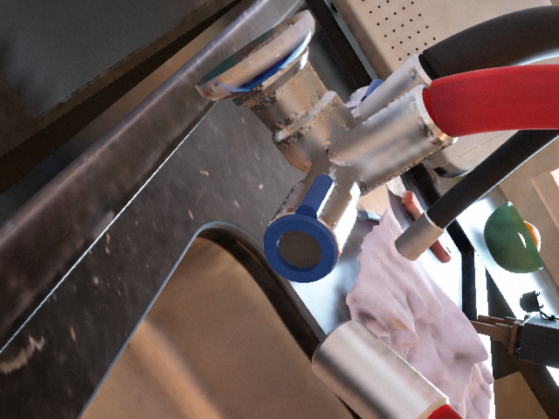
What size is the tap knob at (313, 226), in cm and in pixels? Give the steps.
Physical size ≈ 3.8 cm
Endpoints: (282, 276), (341, 184)
Size in the image = √((341 − 282)² + (276 − 184)²) = 109 px
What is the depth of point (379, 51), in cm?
115.7
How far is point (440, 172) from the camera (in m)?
1.214
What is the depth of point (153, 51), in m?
1.849
